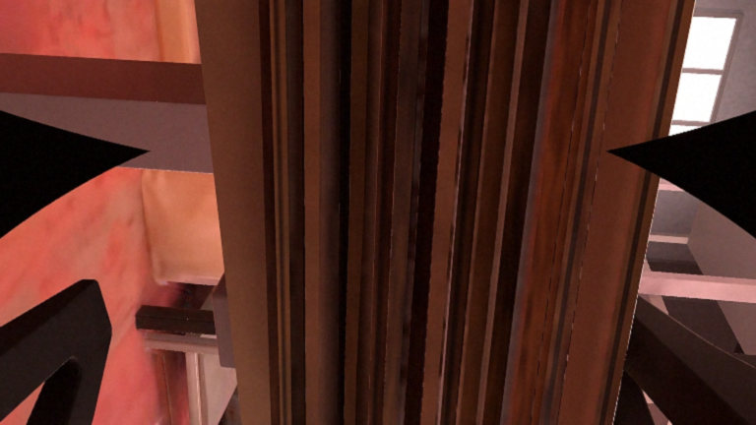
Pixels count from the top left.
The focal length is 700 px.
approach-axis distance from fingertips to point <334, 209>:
2 centimeters
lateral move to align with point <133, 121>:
15 centimeters to the left
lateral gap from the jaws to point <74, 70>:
21 centimeters to the left
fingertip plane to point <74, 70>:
37 centimeters
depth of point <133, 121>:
46 centimeters
